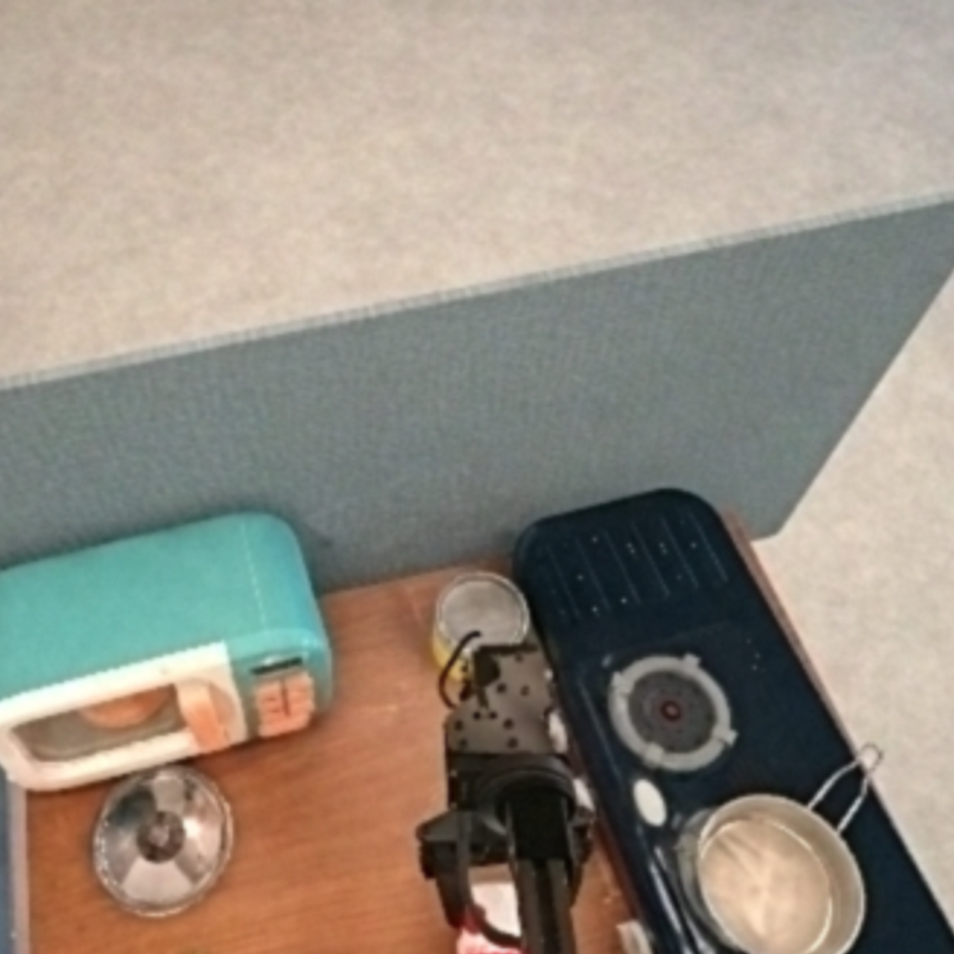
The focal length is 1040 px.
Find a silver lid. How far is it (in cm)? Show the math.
Location: (149, 847)
Edges: (159, 764), (159, 915)
Size in pixels = 915 - 764 = 151 px
Actual size: about 9.8 cm
Depth = focal length * actual size / size in pixels = 1040 * 9.8 / 151 = 67.5 cm
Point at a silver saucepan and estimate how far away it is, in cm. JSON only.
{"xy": [795, 868], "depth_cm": 65.3}
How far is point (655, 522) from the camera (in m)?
0.807
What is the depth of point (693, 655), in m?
0.748
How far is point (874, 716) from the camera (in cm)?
145.7
